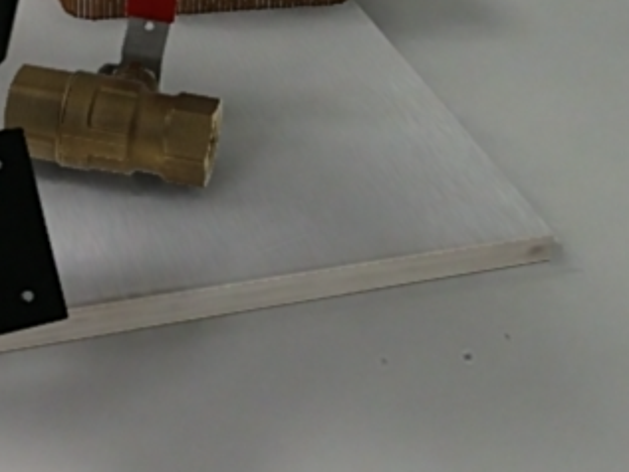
Question: Calculate the distance from the point at (379, 250) to the brass ball valve located at (161, 139). Answer in a sentence.
Answer: I'd say 72 millimetres.

Question: Calculate the distance from the point at (358, 334) to the point at (12, 379). Answer in a sentence.
Answer: I'd say 93 millimetres.

Question: Calculate the distance from the point at (334, 288) to the point at (510, 60). Answer in a sentence.
Answer: I'd say 187 millimetres.

Question: Calculate the distance from the point at (431, 381) to the point at (127, 66). Answer in a sentence.
Answer: I'd say 151 millimetres.

Question: Say which is nearer to the lens: the point at (510, 60) or the point at (12, 379). Tell me briefly.
Answer: The point at (12, 379), I think.

Question: Can you tell how far the brass ball valve located at (161, 139) is from the camera? Tell me briefly.
Answer: Maybe 373 millimetres.

Question: Can you tell how far the point at (379, 250) is from the camera? Tell me briefly.
Answer: Somewhere near 370 millimetres.

